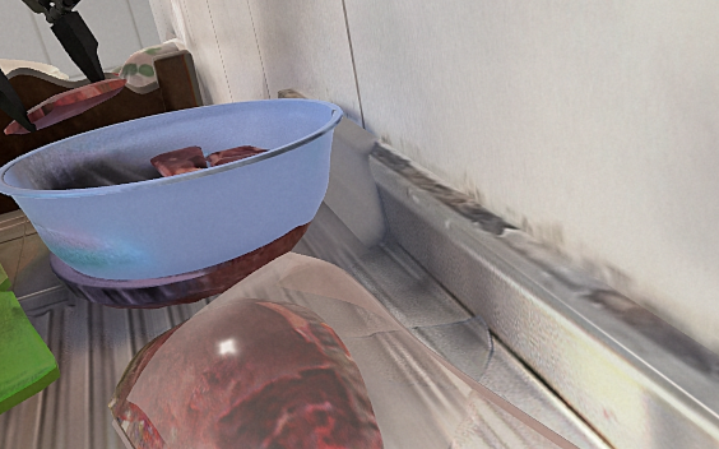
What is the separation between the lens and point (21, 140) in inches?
26.93

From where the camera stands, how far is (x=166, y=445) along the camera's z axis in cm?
27.7

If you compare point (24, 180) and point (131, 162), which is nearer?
point (24, 180)

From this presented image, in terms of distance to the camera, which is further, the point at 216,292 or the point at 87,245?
the point at 216,292

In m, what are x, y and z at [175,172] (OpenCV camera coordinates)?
(-0.148, -0.041, 0.505)

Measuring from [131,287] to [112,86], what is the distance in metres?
0.143

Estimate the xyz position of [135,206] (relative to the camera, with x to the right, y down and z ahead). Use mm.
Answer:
(-130, -11, 368)

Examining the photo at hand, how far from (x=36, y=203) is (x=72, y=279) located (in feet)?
0.211

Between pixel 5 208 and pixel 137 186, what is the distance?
45.4 centimetres

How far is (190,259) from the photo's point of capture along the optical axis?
0.397 m

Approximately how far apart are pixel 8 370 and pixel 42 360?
19 millimetres

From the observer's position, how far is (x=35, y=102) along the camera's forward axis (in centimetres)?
67.0

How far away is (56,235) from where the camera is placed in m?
0.398

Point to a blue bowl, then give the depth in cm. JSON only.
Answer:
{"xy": [112, 200], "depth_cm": 36.5}

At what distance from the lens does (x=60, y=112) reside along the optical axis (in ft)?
1.322

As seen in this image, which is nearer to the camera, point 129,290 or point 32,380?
point 32,380

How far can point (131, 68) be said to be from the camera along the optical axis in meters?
1.349

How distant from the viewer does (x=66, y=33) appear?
1.474 feet
